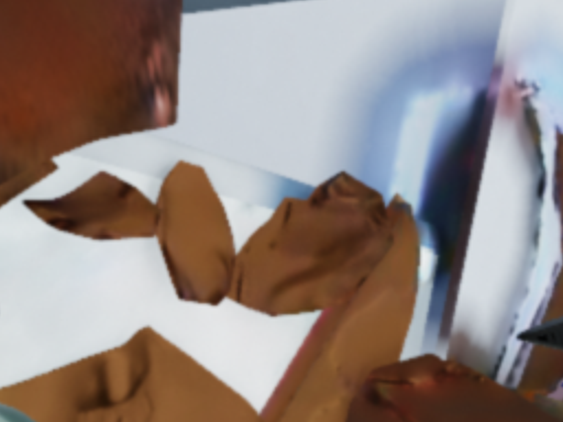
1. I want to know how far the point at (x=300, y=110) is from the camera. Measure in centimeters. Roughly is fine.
approximately 99 cm
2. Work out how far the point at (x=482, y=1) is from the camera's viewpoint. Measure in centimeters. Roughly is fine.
approximately 84 cm
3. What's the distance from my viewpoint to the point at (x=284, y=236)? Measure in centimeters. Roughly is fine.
approximately 62 cm
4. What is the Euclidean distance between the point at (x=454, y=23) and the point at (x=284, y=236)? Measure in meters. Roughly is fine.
approximately 0.38 m
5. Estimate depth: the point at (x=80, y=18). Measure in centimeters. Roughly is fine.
approximately 19 cm
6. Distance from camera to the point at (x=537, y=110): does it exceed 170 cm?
nope
